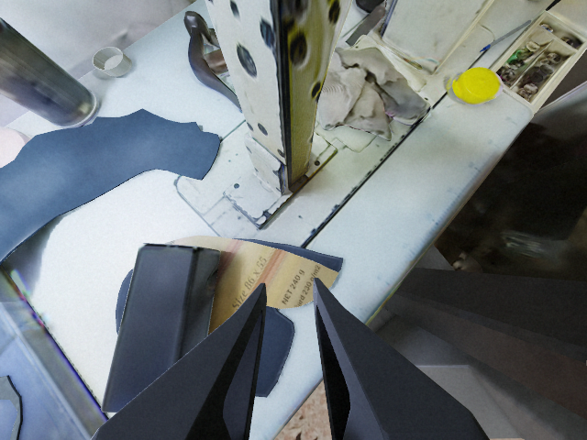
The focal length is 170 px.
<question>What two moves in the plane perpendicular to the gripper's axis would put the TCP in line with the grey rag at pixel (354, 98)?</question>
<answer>Right: 3.2 in; up: 5.3 in.</answer>
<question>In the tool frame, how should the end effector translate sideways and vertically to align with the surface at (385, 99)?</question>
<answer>Right: 4.9 in; up: 5.3 in.</answer>
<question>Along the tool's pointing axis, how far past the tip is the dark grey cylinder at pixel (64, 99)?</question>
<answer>7.0 in.</answer>
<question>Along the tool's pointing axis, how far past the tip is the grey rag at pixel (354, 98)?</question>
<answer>7.0 in.</answer>
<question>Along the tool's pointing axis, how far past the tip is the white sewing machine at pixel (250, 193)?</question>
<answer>4.9 in.</answer>
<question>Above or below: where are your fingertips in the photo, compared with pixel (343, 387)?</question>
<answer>Above.</answer>
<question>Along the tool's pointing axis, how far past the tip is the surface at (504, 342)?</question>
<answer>2.7 in.</answer>
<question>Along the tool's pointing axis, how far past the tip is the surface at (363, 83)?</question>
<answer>7.5 in.</answer>
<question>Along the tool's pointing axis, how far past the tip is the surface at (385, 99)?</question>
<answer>7.4 in.</answer>
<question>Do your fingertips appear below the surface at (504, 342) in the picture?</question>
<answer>No.</answer>
